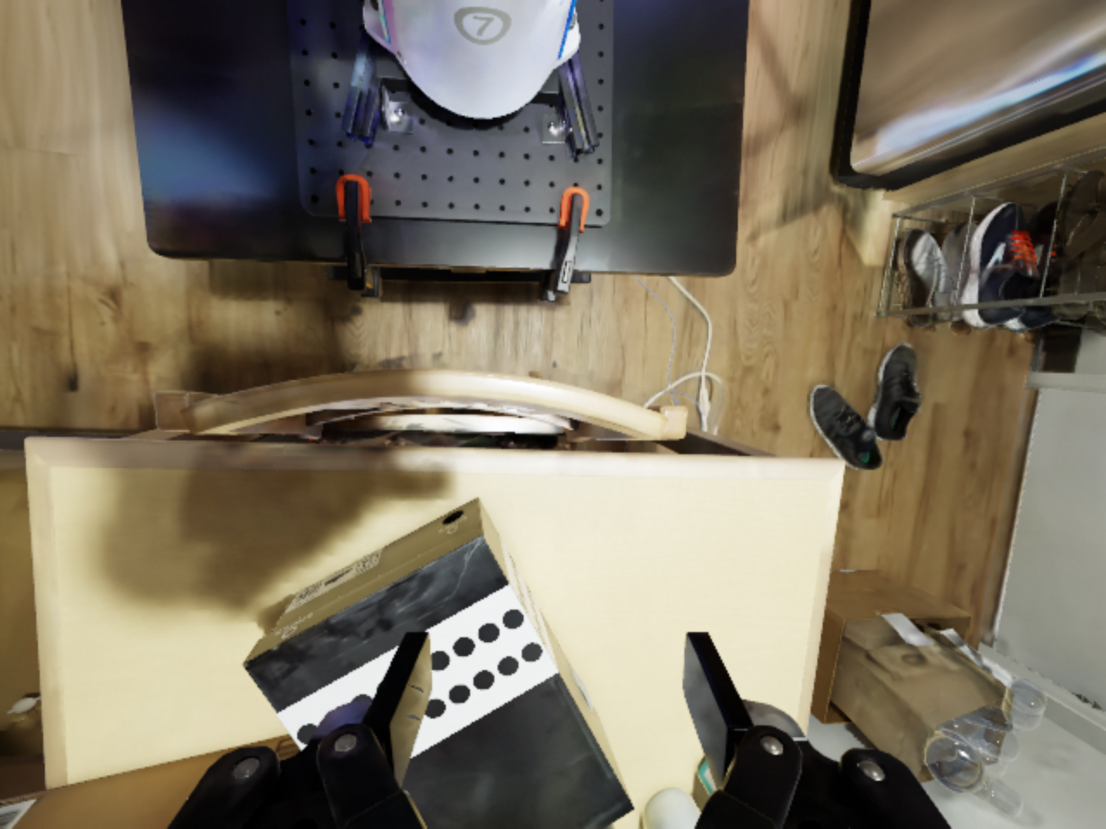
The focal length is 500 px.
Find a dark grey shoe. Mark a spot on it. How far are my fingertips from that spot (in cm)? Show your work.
Where the fingertips would meet: at (557, 637), depth: about 16.7 cm
Dark grey shoe: at (896, 373), depth: about 148.5 cm
Ahead = object depth - fingertip depth = 148.5 - 16.7 = 131.8 cm
Right of the fingertips: about 101.9 cm
Down from the fingertips: about -19.5 cm
Straight-line distance = sqrt(ahead^2 + right^2 + down^2) = sqrt(131.8^2 + 101.9^2 + (-19.5)^2) = 167.7 cm
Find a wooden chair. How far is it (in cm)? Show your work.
Pixel: (260, 415)
Edges: (154, 398), (686, 414)
Size in pixels = sqrt((686 - 154)^2 + (414 - 398)^2) = 532 px
True size: about 46.2 cm
Distance from the camera = focal length * true size / size in pixels = 500 * 46.2 / 532 = 43.4 cm
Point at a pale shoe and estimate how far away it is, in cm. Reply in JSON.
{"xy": [935, 284], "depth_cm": 139.7}
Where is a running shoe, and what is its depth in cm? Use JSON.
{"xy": [989, 272], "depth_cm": 123.0}
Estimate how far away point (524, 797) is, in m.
0.48
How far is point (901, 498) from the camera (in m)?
1.62
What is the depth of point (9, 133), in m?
1.06
